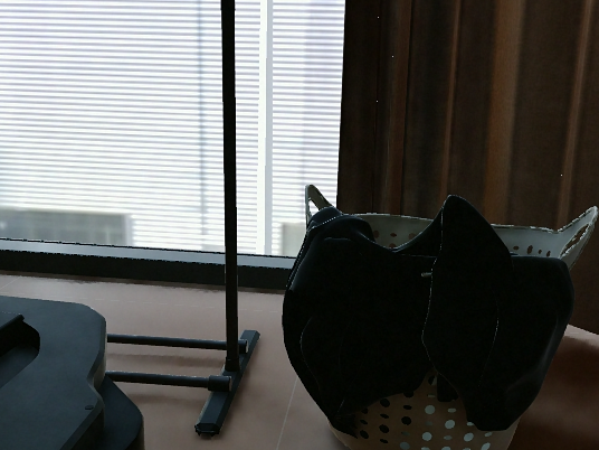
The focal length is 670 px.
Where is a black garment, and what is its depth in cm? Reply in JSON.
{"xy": [514, 301], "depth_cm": 77.3}
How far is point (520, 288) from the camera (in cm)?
78.2
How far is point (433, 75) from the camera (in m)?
1.263
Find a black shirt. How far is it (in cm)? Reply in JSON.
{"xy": [380, 368], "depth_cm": 85.6}
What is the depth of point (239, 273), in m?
1.651
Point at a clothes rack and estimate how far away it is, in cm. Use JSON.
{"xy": [247, 341], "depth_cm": 127.0}
